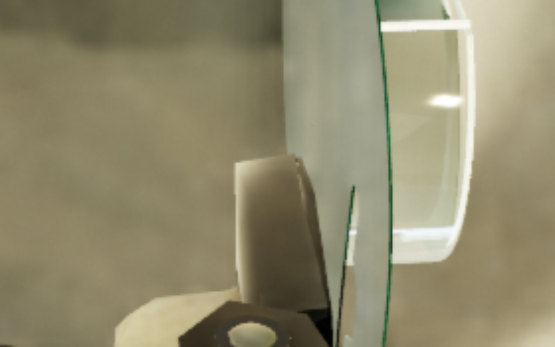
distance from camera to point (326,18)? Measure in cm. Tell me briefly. Depth: 21.3 cm.
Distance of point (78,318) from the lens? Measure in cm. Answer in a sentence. I'd estimate 32.7 cm.
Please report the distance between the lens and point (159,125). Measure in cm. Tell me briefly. About 29.7 cm from the camera.
